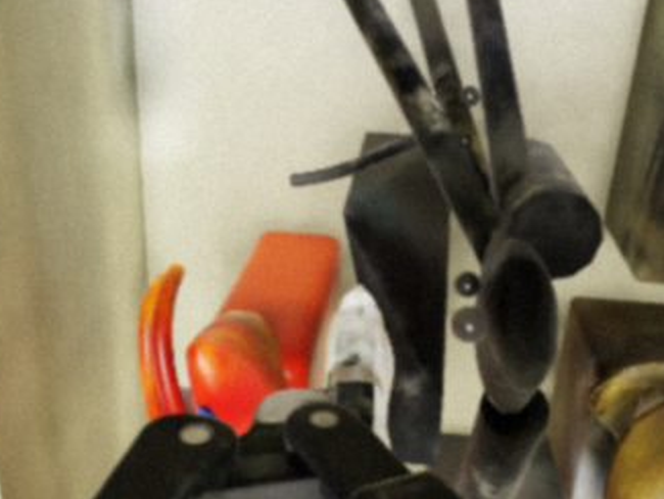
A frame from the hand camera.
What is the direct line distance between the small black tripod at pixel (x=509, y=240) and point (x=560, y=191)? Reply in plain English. Measured point to point, the small black tripod at pixel (x=509, y=240) and point (x=560, y=191) are 1.5 cm apart.
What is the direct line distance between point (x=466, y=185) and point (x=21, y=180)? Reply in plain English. Measured point to point, point (x=466, y=185) and point (x=21, y=180) are 16.5 cm apart.
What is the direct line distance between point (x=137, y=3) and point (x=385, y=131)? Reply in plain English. Measured point to point, point (x=137, y=3) and point (x=385, y=131) are 13.0 cm apart.
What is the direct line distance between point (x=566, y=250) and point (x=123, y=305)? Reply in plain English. Measured point to point, point (x=566, y=250) and point (x=123, y=305) are 27.0 cm apart.
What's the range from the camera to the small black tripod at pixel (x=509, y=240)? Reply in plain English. Along the camera's viewing axis, the small black tripod at pixel (x=509, y=240) is 18.2 cm out.
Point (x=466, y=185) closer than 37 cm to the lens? Yes.
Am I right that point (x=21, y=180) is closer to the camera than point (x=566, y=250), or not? No.
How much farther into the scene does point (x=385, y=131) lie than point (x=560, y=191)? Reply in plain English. Along the depth axis, point (x=385, y=131) lies beyond point (x=560, y=191) by 21.5 cm.
